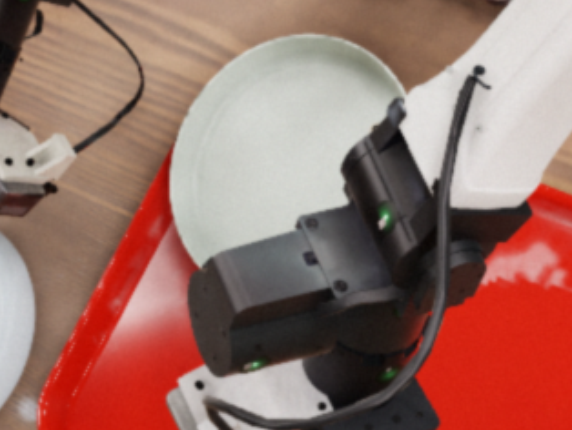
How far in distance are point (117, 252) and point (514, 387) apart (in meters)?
0.298

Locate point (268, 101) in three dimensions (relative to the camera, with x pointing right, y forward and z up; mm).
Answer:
(-12, 1442, 78)

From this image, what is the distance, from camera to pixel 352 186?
1044mm

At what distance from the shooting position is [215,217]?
4.725 feet

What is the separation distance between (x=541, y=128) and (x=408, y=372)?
0.129 m

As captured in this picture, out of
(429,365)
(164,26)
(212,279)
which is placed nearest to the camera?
(212,279)

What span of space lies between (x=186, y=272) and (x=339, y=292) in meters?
0.410

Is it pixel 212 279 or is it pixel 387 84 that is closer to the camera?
pixel 212 279

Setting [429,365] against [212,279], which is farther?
[429,365]

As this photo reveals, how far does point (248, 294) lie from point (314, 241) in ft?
0.155

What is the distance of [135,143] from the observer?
58.91 inches

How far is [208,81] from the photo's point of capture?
4.892ft

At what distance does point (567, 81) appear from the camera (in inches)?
37.33

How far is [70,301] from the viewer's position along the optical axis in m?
1.472

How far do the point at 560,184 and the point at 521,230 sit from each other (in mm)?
39

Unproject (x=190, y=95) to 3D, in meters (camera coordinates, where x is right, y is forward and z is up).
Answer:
(-0.068, 1.493, 0.084)

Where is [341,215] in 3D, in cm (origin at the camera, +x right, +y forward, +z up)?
(2.8, 106.8, 0.0)

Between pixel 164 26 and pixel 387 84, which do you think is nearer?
pixel 387 84

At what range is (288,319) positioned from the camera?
1053 mm

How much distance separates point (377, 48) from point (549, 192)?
0.179 m

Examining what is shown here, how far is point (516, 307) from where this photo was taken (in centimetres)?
134.2

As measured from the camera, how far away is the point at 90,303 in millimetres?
1442

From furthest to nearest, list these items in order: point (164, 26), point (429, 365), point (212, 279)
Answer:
point (164, 26), point (429, 365), point (212, 279)
